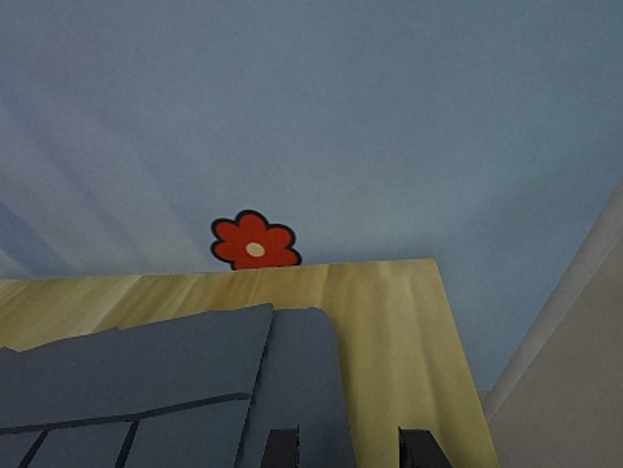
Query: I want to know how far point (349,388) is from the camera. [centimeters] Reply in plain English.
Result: The distance between the lens and point (349,388) is 12.6 cm.
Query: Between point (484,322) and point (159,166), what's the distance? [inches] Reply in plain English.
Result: The actual distance between point (484,322) and point (159,166) is close to 12.0 in.
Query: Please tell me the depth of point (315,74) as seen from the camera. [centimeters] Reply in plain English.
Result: From the lens, point (315,74) is about 13.1 cm away.
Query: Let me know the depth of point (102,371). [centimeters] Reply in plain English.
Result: Along the camera's viewing axis, point (102,371) is 13.4 cm out.
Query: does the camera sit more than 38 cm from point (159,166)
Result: No
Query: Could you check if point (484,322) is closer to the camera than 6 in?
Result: No
